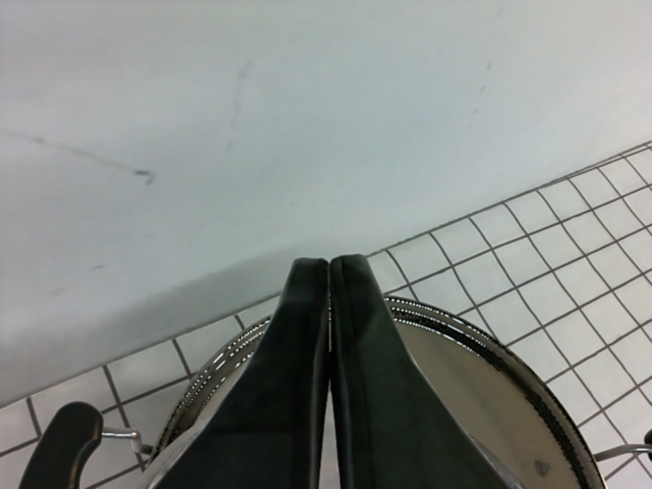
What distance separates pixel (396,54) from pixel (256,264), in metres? 0.174 m
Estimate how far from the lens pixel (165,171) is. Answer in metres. 0.251 m
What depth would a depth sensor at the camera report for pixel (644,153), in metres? 0.655 m
